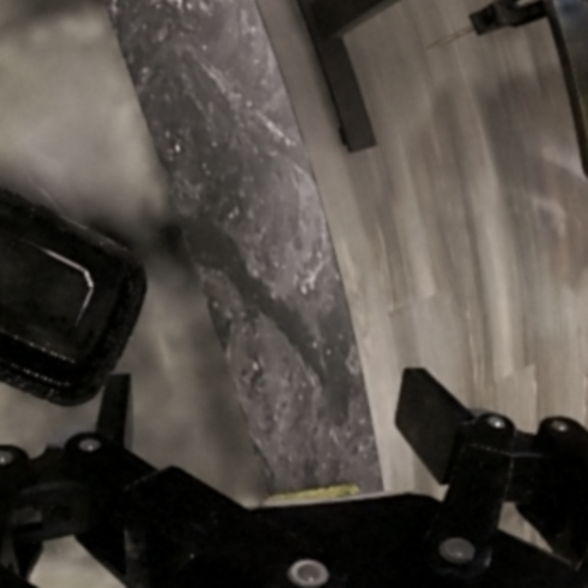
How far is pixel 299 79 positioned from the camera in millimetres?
1136

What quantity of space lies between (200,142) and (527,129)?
1297 mm

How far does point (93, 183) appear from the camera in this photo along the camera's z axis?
41.1 cm

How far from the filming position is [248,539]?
77 mm

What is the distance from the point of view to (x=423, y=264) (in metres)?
1.33

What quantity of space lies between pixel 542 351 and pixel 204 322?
136.8 centimetres

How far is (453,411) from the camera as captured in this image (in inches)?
5.48

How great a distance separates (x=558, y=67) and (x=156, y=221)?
137.6 centimetres

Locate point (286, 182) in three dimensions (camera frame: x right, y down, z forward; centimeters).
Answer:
(-0.4, -6.6, 30.9)

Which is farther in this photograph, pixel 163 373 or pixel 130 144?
pixel 163 373

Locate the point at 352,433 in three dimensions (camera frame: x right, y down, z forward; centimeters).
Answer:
(4.4, 9.8, 36.6)

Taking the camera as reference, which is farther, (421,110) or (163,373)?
(421,110)

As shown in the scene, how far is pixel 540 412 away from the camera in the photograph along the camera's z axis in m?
1.58

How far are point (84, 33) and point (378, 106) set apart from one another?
3.060 ft

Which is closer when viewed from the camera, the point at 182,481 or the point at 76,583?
the point at 182,481

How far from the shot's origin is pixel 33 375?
40.4cm

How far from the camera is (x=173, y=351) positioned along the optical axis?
46.6 cm
